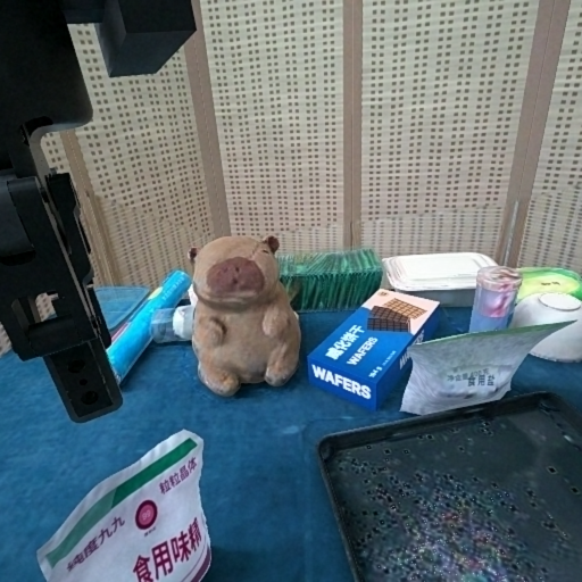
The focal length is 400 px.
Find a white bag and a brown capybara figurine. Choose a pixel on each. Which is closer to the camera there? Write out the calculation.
White bag: pixel (460, 367), depth ≈ 40.6 cm
Brown capybara figurine: pixel (262, 326), depth ≈ 49.5 cm
Depths: 40.6 < 49.5
Closer to the camera: white bag
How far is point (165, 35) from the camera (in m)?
0.147
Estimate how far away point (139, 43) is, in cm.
15.3
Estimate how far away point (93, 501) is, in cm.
25.2
